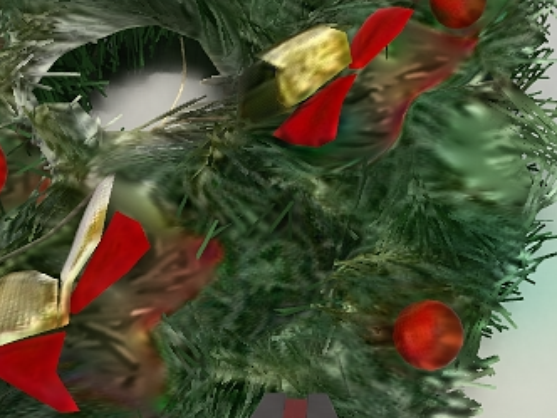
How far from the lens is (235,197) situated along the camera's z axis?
0.942 ft

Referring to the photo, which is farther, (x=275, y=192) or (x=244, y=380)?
(x=275, y=192)

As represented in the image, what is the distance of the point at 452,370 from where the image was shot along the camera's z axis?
0.271 meters

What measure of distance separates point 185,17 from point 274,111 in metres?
0.069

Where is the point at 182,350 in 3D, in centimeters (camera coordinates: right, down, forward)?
(-3.3, 4.8, 27.2)

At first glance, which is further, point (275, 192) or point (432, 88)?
point (432, 88)

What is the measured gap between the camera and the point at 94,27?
306 mm

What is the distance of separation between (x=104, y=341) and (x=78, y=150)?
67 mm

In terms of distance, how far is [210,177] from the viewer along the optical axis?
0.944ft

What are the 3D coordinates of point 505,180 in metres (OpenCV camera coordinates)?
(0.088, -0.011, 0.301)

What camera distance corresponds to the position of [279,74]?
291mm

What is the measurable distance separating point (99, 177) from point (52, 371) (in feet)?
0.246

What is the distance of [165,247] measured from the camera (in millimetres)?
288

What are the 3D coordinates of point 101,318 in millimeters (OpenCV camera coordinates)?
(-61, 38, 277)

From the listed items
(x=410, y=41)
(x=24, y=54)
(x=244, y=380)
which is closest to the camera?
(x=244, y=380)

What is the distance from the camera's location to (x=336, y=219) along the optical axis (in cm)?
27.3

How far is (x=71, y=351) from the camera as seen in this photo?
271 millimetres

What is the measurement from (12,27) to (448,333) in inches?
7.72

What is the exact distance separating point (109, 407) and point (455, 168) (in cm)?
14.8

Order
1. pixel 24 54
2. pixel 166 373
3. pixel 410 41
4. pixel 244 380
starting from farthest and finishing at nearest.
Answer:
pixel 410 41 > pixel 24 54 > pixel 166 373 > pixel 244 380

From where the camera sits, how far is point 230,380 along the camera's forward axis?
0.251 metres

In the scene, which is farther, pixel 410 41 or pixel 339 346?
pixel 410 41

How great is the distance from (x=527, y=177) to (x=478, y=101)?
0.116ft
